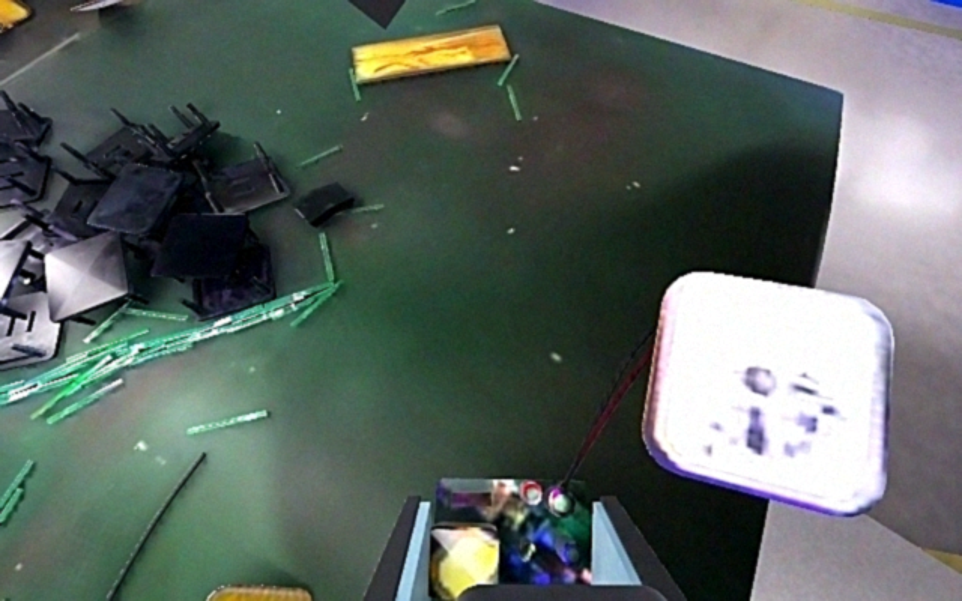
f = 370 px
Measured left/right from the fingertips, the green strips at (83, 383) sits 21cm to the left.
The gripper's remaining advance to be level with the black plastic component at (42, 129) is 17cm.
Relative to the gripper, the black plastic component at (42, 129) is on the left.
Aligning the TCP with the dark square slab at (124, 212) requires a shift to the left.
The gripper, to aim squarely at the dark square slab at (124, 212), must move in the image up.
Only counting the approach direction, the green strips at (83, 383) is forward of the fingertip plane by 8cm.
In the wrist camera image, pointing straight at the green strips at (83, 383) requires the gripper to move up.
